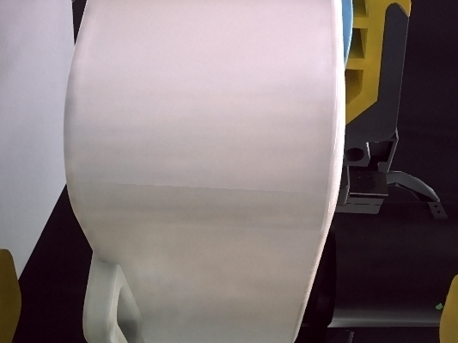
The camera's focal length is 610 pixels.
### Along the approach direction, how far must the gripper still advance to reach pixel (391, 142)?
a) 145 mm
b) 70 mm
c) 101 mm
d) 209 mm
c) 101 mm

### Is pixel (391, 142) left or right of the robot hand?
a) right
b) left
a) right

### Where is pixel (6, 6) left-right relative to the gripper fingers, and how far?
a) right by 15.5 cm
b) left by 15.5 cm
b) left by 15.5 cm

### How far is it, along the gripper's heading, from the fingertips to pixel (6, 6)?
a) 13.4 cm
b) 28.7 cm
b) 28.7 cm

